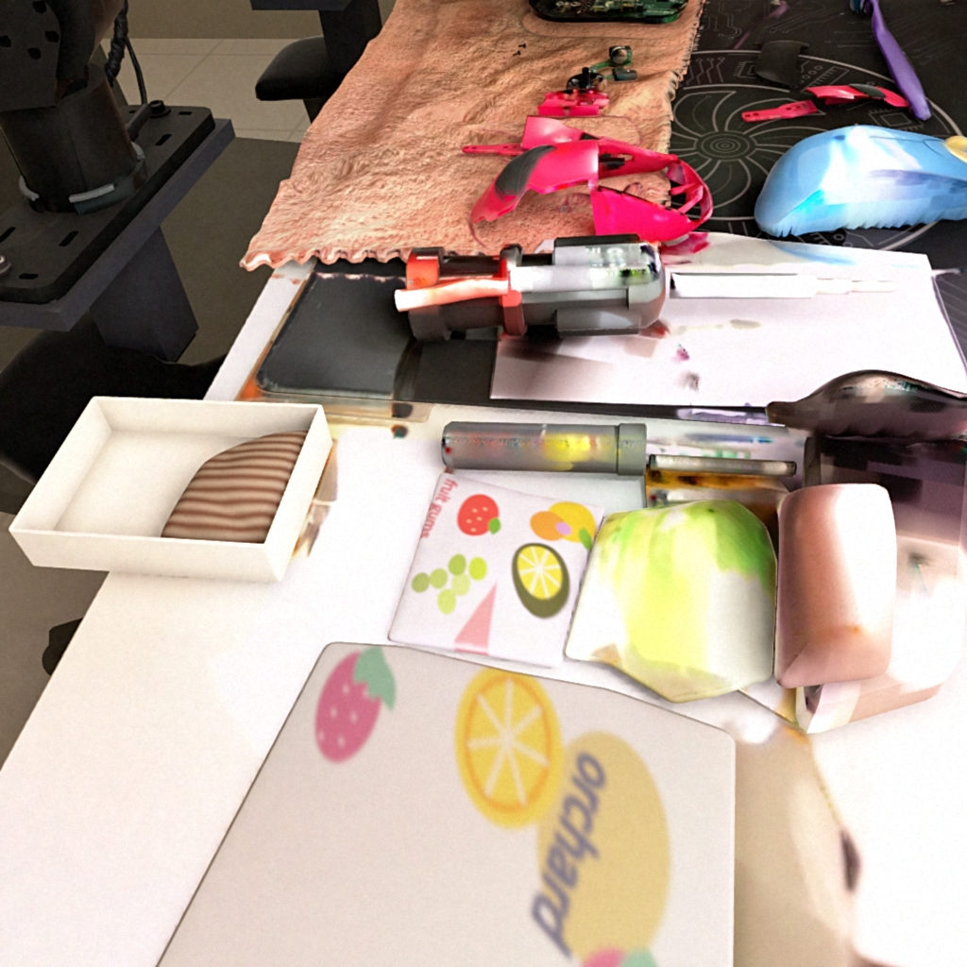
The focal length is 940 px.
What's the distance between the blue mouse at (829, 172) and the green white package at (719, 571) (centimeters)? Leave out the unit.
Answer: 22.9
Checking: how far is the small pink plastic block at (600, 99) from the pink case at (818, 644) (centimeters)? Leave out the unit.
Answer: 40.4
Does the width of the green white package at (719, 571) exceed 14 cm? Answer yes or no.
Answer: No
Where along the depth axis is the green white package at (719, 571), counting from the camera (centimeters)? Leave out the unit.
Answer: 31.7
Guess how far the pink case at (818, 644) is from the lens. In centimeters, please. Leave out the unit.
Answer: 26.5
